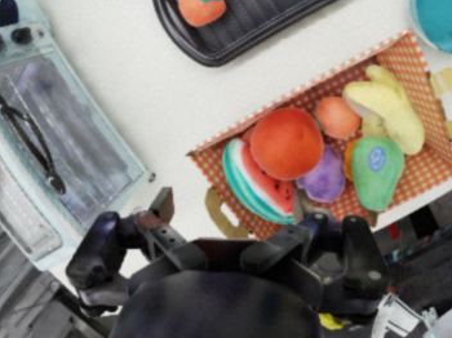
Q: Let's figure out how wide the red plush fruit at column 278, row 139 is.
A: 7.7cm
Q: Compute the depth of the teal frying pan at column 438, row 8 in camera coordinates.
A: 27.9cm
